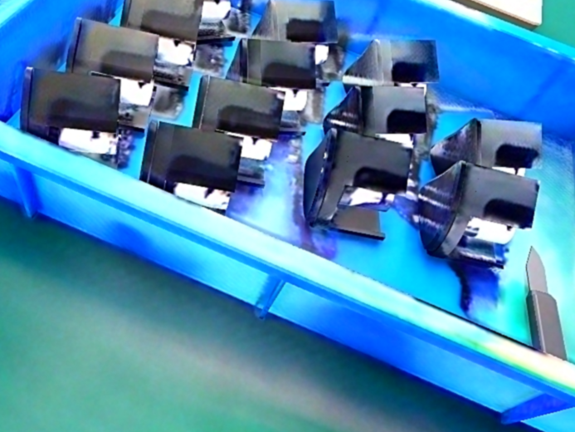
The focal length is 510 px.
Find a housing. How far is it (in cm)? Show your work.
Position in the image: (346, 179)
Edge pixels: (303, 174), (405, 193)
Size in pixels = sqrt((405 - 303)^2 + (193 - 174)^2) = 104 px
Actual size ≈ 7.1 cm
Distance = focal length * actual size / size in pixels = 510 * 7.1 / 104 = 34.8 cm
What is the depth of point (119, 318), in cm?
28.6
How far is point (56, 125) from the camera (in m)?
0.299
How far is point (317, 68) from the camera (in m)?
0.438
